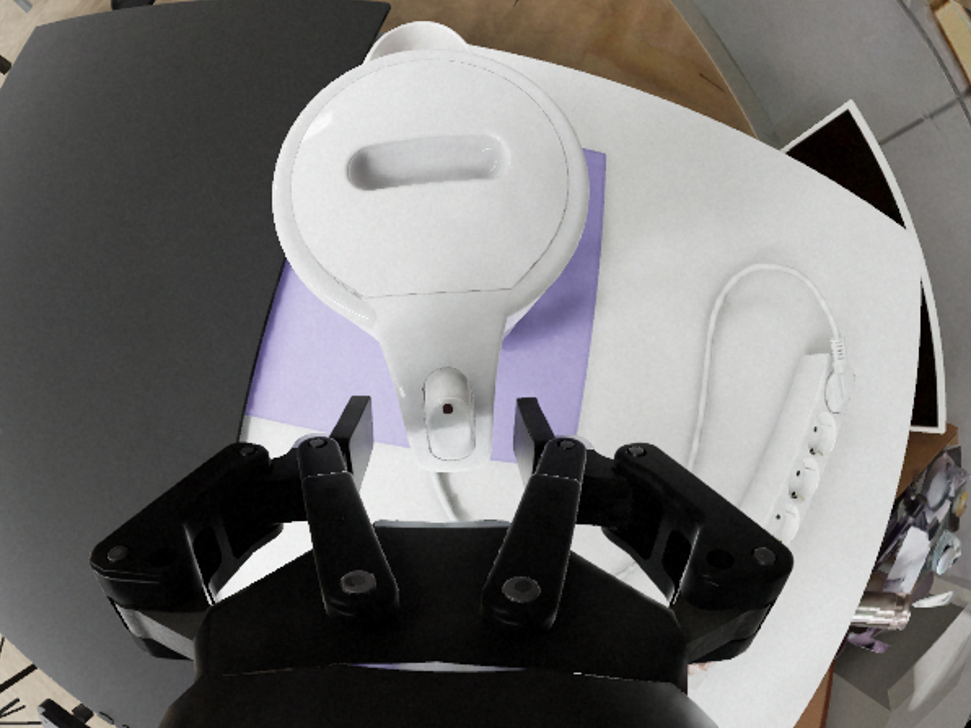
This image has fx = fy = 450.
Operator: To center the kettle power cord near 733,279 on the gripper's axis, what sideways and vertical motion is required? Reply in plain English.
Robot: Correction is 23.7 centimeters to the right and 3.8 centimeters up.
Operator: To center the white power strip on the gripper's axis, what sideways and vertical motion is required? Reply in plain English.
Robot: Correction is 29.1 centimeters to the right and 8.6 centimeters down.
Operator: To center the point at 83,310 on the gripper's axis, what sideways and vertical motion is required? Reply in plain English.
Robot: Correction is 34.1 centimeters to the left and 1.4 centimeters up.
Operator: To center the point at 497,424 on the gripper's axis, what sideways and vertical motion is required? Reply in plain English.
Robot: Correction is 3.8 centimeters to the right and 7.3 centimeters down.
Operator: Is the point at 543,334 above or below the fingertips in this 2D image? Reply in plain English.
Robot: The point at 543,334 appears above the fingertips in the 2D image.
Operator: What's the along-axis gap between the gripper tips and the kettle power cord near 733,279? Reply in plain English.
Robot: About 16.5 centimeters, forward only.
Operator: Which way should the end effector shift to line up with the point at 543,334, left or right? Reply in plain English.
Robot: Should be right.
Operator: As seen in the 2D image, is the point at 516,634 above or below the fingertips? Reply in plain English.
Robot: In the 2D image, the point at 516,634 is below the fingertips.
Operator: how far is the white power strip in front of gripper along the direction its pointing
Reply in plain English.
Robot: 10.0 centimeters in the pointing direction.
